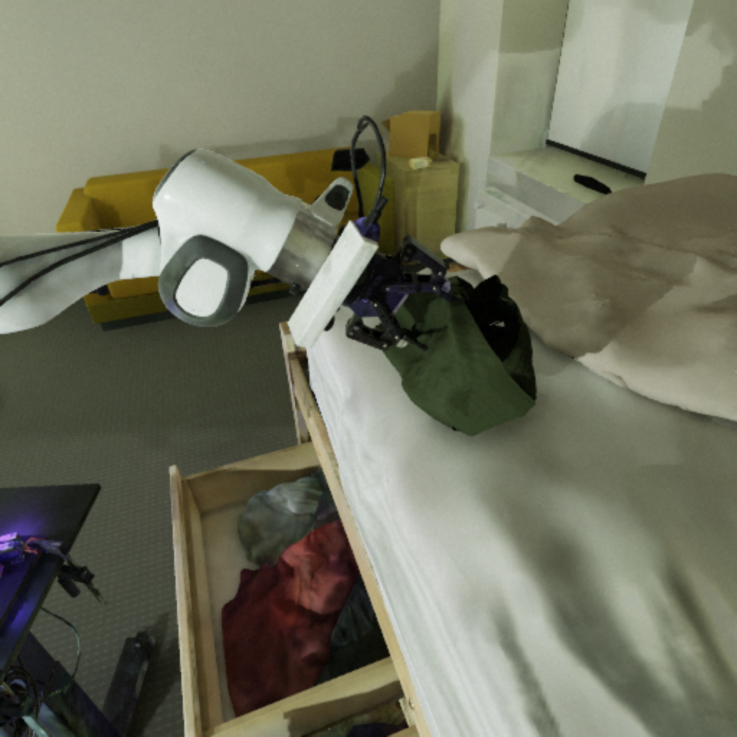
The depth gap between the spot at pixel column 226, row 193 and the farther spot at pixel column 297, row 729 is 0.419 m.
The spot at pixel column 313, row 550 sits 1.101 m from the camera.
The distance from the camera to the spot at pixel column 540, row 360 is 0.800 m.
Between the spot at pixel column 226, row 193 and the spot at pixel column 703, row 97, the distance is 2.087 m.
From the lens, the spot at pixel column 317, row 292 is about 0.514 m away.
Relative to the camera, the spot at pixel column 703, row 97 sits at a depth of 1.864 m.
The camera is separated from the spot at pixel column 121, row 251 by 0.630 m.
